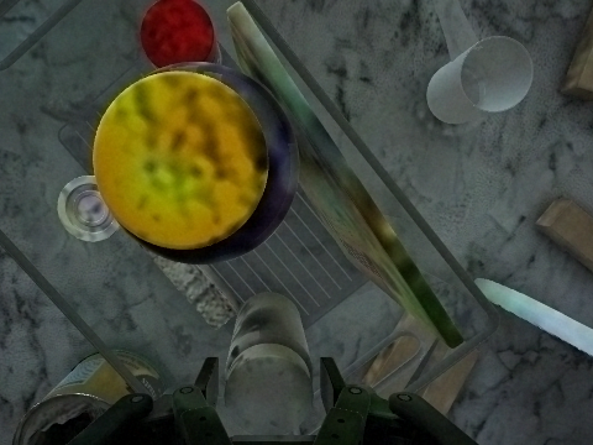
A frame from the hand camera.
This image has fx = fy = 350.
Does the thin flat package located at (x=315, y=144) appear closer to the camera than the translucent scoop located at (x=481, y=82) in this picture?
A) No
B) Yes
B)
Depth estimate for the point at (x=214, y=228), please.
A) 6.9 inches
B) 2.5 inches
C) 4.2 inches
C)
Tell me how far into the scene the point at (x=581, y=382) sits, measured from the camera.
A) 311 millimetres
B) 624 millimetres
A)
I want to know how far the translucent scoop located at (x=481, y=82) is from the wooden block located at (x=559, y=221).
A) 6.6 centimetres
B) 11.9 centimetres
B)
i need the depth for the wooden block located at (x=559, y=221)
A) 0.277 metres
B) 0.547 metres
A)
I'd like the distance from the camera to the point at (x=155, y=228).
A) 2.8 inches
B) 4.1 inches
B)
